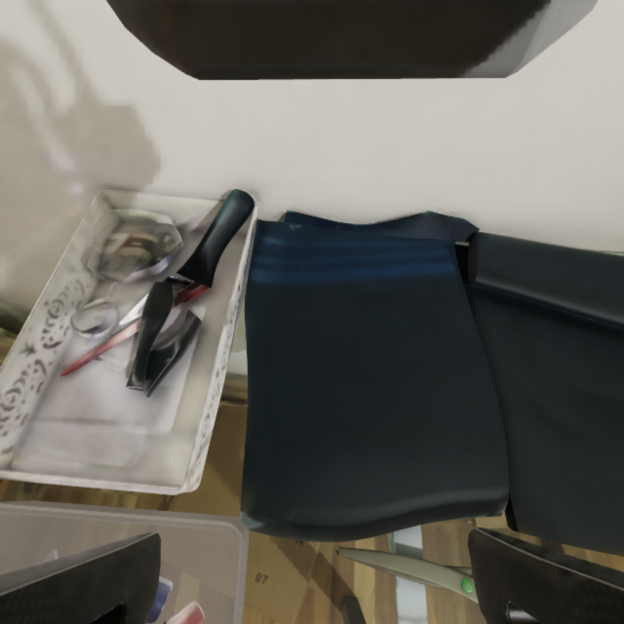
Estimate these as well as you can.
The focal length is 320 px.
Query: Tell me the horizontal and vertical moves to align the end effector with the thin red rod seen at x=81, y=361. (Unit: mm) Digits only. Positive means left and up.
Result: +205, +30
Query: Before grasping, in my camera's picture, do I need to go up or down to point straight at the small round disc?
Result: up
Query: Tell me whether the jaws would still fall short of the small round disc once pushed 500 millimetres along their axis. Yes or no?
Result: no
Query: Ignoring left-right and up-down, how far ahead of the fingers along the gripper's pointing direction is the thin red rod seen at x=81, y=361 (mm)? Digits only.
Result: 203
Query: Tool tip moves 300 millimetres along its heading. Still short of the point at x=15, y=442 afterwards? Yes or no?
Result: no
Query: Determine whether the point at x=588, y=517 is within 100 millimetres of the end-effector fingertips. Yes or no?
Result: no
